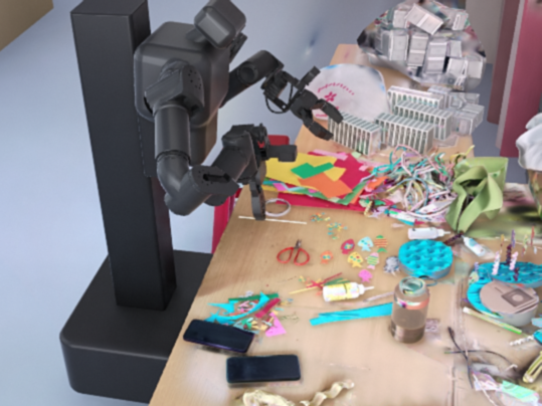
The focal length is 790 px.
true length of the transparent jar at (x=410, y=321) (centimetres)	16
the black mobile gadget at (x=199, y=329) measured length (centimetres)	17
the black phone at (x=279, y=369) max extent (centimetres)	17
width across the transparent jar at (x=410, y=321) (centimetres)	8
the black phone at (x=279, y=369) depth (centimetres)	179
